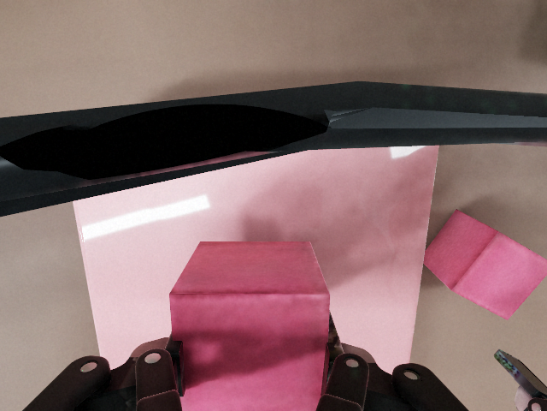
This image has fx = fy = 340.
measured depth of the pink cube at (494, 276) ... 0.278 m
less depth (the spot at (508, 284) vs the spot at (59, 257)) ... the spot at (508, 284)
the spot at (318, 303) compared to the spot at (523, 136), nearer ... the spot at (523, 136)
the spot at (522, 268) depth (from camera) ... 0.277 m
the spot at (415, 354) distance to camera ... 0.372 m
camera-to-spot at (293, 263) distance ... 0.154 m
